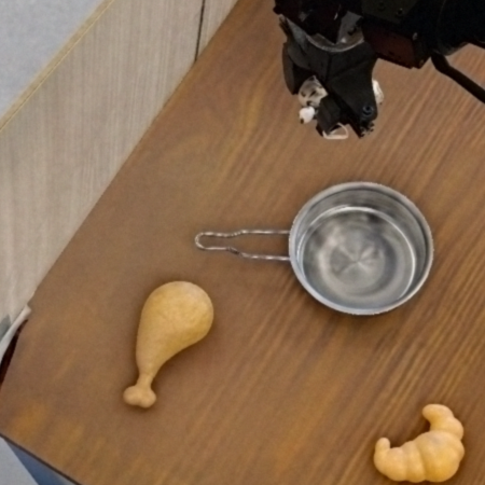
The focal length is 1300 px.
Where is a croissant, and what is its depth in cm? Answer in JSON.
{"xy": [438, 447], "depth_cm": 85.2}
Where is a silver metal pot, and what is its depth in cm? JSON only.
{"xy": [360, 261], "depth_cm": 93.1}
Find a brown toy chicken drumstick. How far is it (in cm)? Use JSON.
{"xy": [166, 306], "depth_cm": 89.1}
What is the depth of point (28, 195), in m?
0.840
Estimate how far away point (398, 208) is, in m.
0.925
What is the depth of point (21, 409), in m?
0.912
